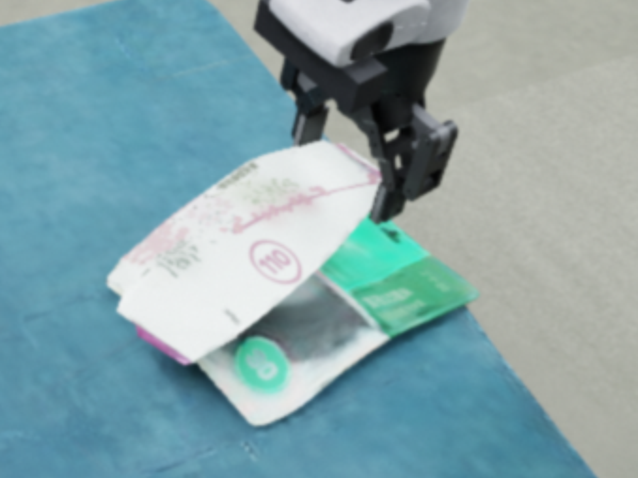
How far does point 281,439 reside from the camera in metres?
1.049

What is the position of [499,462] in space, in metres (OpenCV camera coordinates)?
(0.119, 0.147, 1.054)

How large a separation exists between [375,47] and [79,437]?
0.313 m

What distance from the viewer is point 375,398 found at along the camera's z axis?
108.5 centimetres

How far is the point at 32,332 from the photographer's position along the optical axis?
109.7cm

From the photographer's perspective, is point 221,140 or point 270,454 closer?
point 270,454

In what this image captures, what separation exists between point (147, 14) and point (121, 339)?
386 millimetres

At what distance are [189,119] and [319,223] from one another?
0.751ft

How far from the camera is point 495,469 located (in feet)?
3.442

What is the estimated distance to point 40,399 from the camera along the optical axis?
1053 millimetres

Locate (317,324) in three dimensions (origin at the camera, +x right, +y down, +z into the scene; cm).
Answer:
(-0.1, 5.8, 109.6)

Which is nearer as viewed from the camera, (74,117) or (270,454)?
(270,454)

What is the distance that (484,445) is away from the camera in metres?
1.064

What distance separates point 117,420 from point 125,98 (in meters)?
0.341

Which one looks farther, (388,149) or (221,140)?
(221,140)

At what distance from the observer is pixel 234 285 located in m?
1.046

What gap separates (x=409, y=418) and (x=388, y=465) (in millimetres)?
45

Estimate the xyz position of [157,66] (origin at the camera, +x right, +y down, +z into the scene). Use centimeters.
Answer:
(-13.3, -14.2, 133.1)

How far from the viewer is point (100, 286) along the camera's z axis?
3.726 feet

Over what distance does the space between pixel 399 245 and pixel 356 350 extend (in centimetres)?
12.2

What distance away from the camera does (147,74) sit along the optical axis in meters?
1.322
